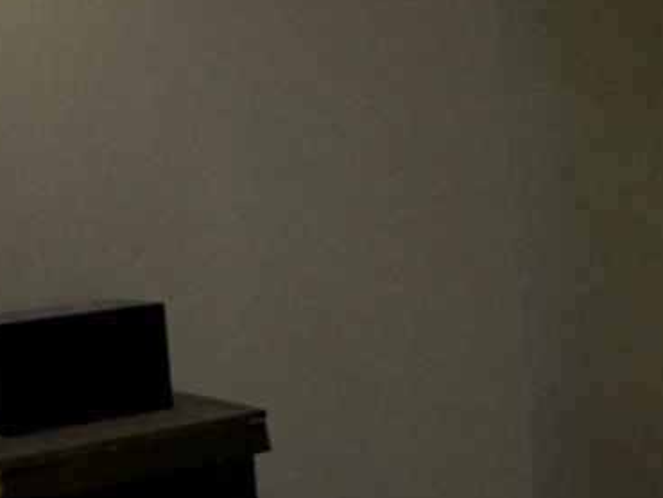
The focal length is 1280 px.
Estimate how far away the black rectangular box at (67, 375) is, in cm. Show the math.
True span: about 33.2 cm
Edges: (59, 306), (74, 426)
Apparent span = sqrt((74 - 59)^2 + (426 - 306)^2) = 121 px
Depth = focal length * true span / apparent span = 1280 * 33.2 / 121 = 351.2 cm
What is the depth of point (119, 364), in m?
3.383
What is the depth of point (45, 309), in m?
3.544
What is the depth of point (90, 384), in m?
3.341
